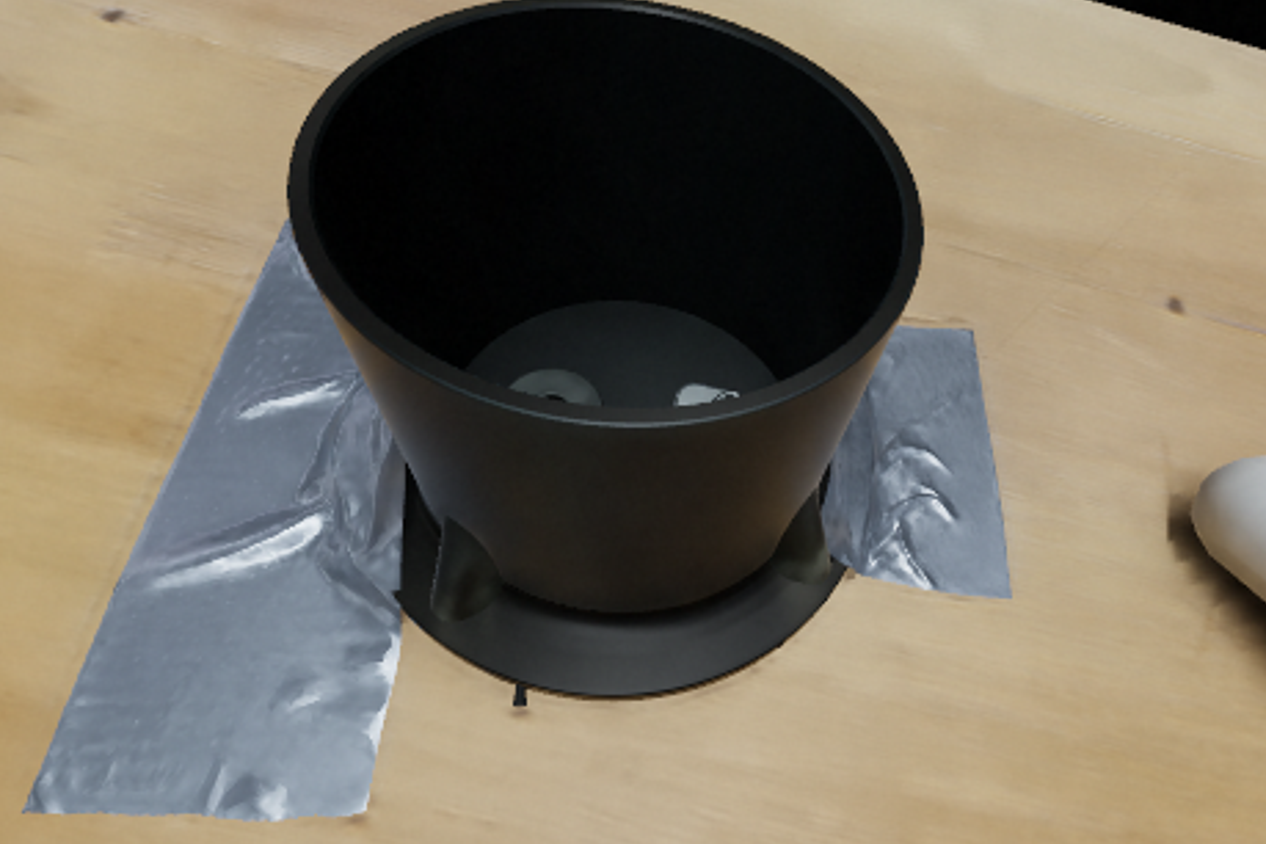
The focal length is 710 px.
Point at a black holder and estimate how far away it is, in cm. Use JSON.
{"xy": [475, 128], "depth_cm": 11.3}
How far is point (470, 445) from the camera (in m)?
0.081
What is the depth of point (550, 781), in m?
0.118
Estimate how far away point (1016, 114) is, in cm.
22.2
